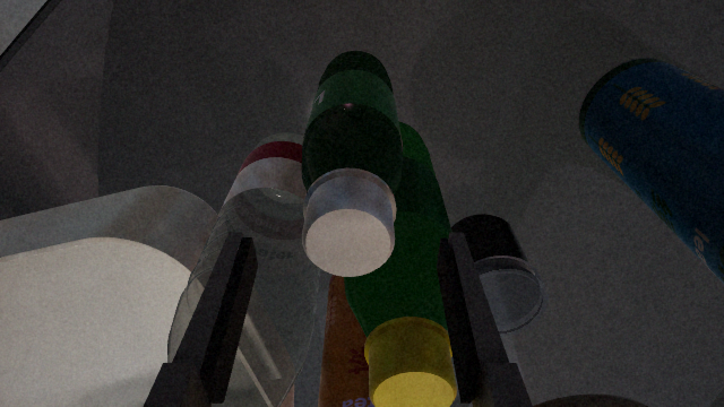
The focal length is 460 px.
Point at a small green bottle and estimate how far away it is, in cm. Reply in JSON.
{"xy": [345, 182], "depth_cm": 14.9}
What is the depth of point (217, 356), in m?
0.102
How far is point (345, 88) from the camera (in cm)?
20.9
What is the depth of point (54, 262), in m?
0.363
